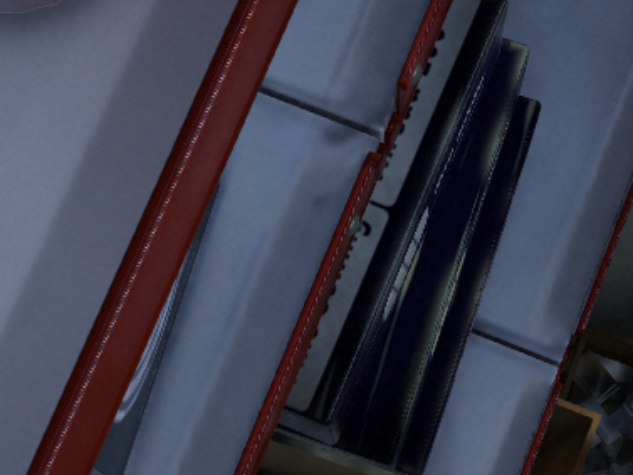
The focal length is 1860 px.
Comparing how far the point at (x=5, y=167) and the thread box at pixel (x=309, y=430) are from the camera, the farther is the thread box at pixel (x=309, y=430).
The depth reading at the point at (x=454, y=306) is 93.9 cm.
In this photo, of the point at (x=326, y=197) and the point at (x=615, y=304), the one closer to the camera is the point at (x=326, y=197).
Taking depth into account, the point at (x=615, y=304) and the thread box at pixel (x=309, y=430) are 92.2 cm apart.
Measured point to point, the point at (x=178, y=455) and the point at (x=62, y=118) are 32.4 cm apart.
